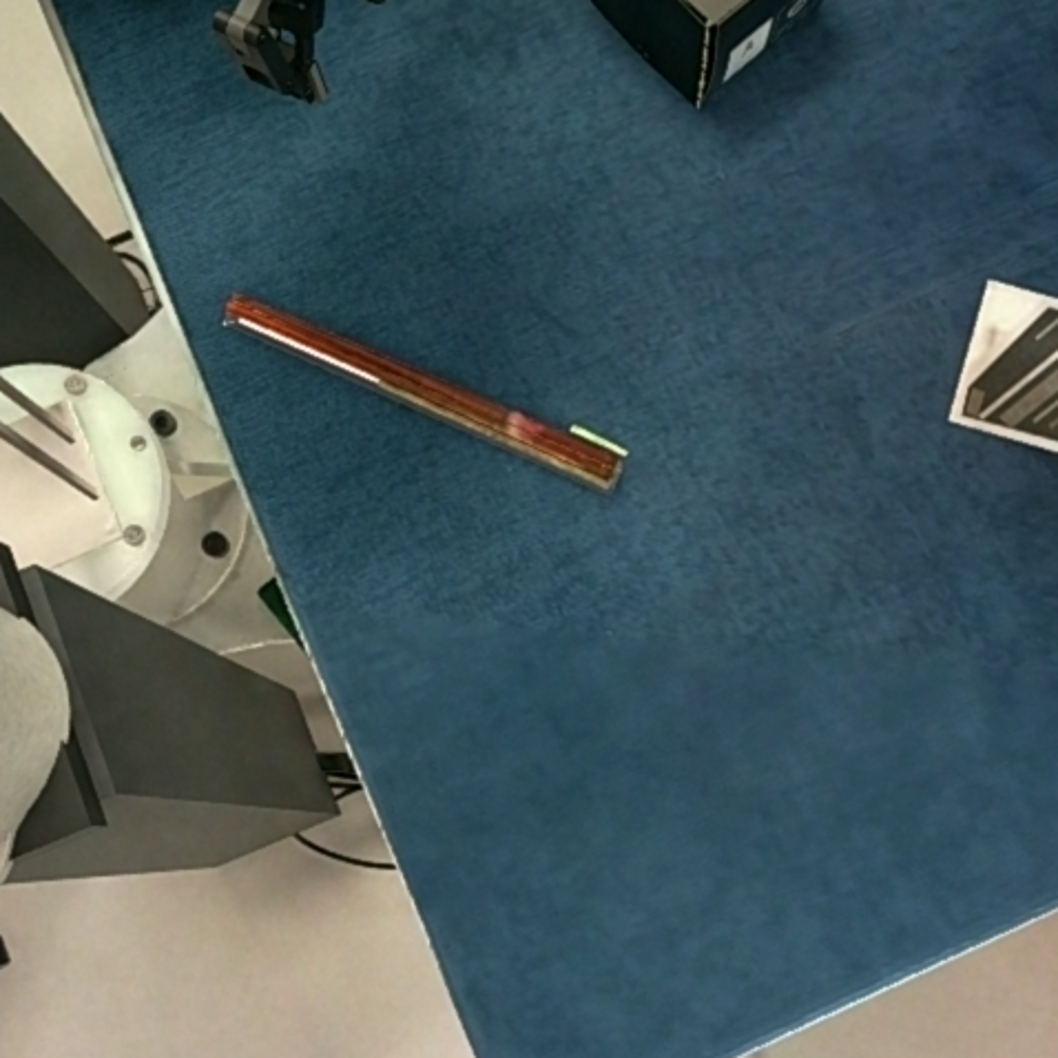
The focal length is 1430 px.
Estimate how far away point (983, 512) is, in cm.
81.3
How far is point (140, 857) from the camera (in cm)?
112.2
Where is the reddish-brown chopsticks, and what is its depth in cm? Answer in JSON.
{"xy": [421, 392], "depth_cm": 81.9}
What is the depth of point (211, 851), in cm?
129.8
